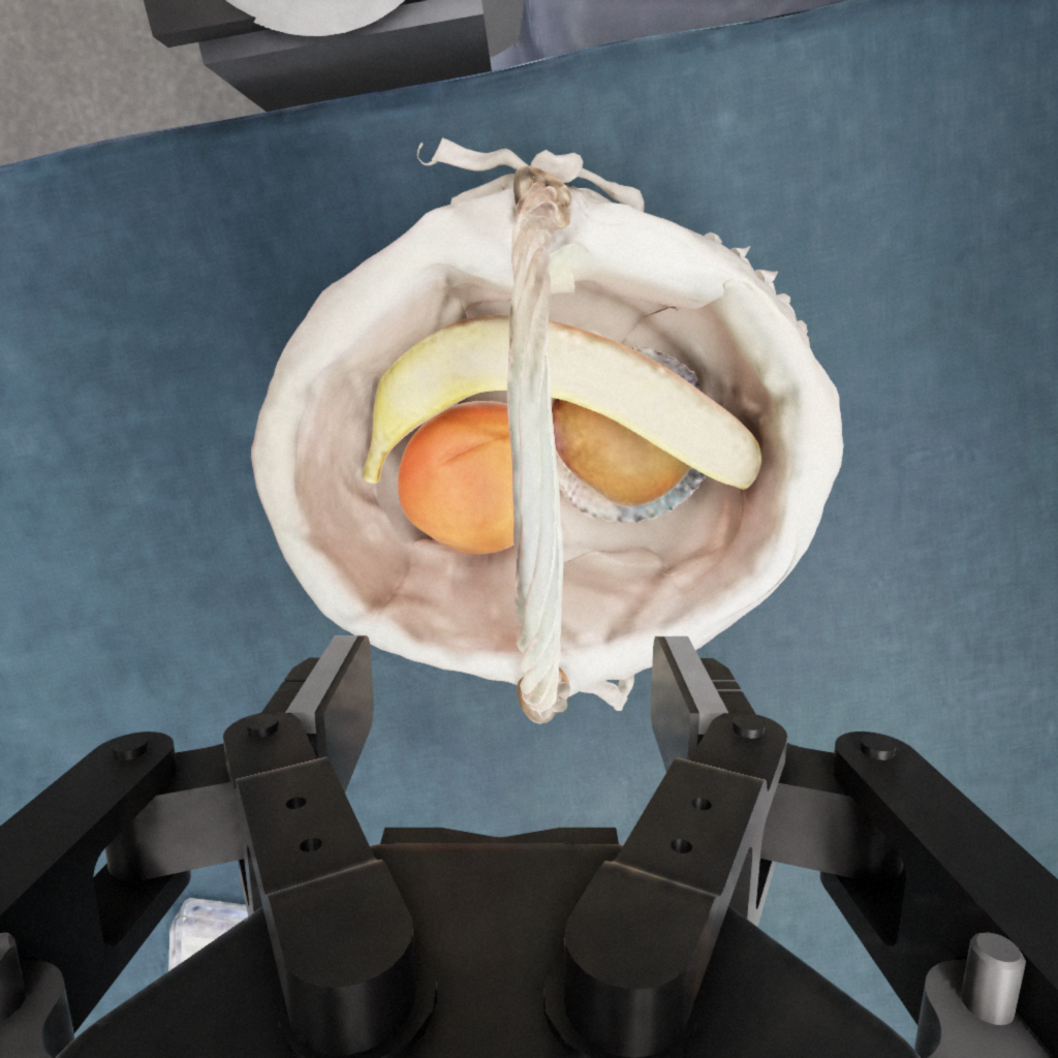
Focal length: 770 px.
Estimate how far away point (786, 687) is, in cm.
47.2
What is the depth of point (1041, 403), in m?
0.425
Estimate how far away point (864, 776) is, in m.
0.111
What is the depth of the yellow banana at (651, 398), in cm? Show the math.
Real span: about 3.0 cm
Edges: (635, 432), (667, 368)
Apparent span = sqrt((667 - 635)^2 + (432 - 368)^2) = 72 px
Depth = focal length * real span / apparent span = 770 * 3.0 / 72 = 32.1 cm
